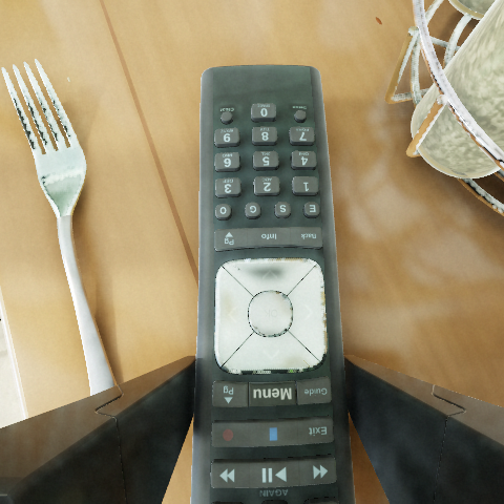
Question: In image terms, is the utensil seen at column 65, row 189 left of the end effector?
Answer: Yep

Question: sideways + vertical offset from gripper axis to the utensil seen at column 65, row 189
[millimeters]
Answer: The gripper should go 93 mm to the left and 58 mm up.

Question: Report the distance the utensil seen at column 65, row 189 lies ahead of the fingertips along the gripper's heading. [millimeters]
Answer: I'd say 47 mm.

